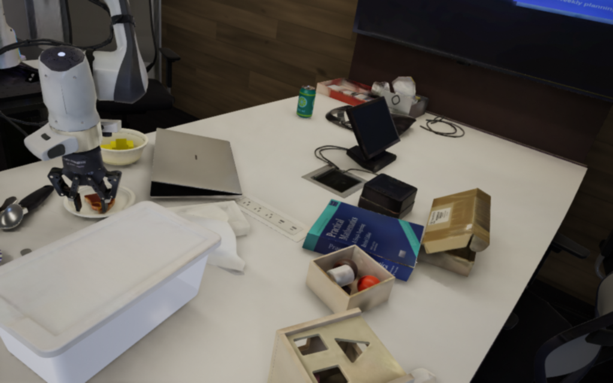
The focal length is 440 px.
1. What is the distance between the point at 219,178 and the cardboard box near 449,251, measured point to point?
roughly 61.8 centimetres
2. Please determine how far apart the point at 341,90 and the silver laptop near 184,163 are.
roughly 119.4 centimetres
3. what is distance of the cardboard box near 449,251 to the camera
roughly 108.4 centimetres
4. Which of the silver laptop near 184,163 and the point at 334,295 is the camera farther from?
the silver laptop near 184,163
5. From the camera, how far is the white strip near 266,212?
roughly 111.1 centimetres
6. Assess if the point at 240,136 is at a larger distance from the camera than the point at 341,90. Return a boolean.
false
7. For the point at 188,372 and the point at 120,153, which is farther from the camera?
the point at 120,153
